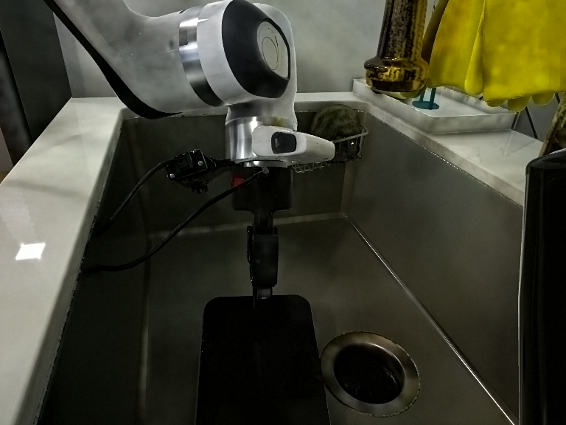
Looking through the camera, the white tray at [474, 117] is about 532 mm away.
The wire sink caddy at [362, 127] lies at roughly 678 mm from the camera.
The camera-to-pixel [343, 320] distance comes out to 552 mm.
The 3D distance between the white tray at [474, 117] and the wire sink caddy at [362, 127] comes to 194 mm.
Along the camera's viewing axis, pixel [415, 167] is 554 mm out.
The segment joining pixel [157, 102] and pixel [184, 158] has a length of 82 mm.
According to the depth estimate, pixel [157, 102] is 394 mm from the camera.
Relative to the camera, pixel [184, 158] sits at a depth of 357 mm.
